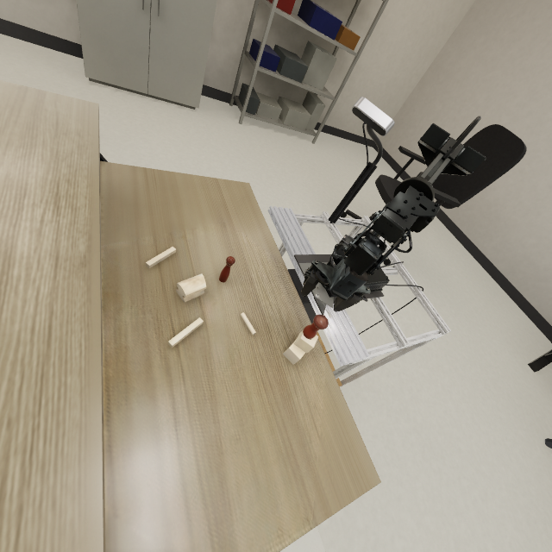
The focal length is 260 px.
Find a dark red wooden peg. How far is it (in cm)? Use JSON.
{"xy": [319, 322], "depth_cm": 44.6}
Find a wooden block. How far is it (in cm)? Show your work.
Pixel: (187, 286)
Endpoints: (178, 294), (205, 282)
Size in pixels = √((205 - 178)² + (294 - 282)²) = 30 px
True size ≈ 5.4 cm
Depth = focal length · true size / size in pixels = 260 · 5.4 / 30 = 46.8 cm
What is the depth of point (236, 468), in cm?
37.1
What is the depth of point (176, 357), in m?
0.429
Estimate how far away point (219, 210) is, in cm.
69.5
